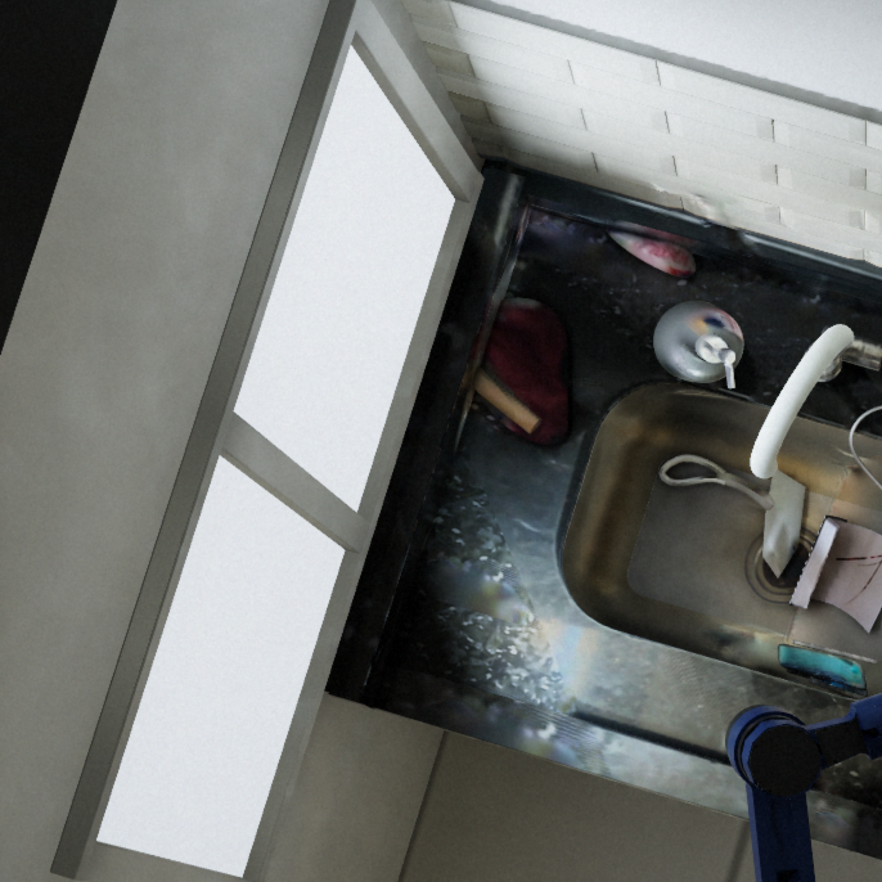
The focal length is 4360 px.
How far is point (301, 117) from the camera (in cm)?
392.2
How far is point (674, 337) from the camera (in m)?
4.798
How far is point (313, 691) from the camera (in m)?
4.669
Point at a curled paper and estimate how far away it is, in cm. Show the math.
Position in the image: (858, 562)
Endpoints: (837, 606), (869, 529)
Span in the image = sqrt((869 - 837)**2 + (606 - 529)**2) = 83 px
Physical span ~ 9.6 cm
Distance = focal length * physical span / span in the image = 4360 * 9.6 / 83 = 504.3 cm
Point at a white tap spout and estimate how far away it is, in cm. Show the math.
Position in the image: (790, 409)
Endpoints: (754, 472), (842, 324)
Span in the image = sqrt((842 - 754)**2 + (472 - 324)**2) = 172 px
Physical span ~ 17.9 cm
Distance = focal length * physical span / span in the image = 4360 * 17.9 / 172 = 453.7 cm
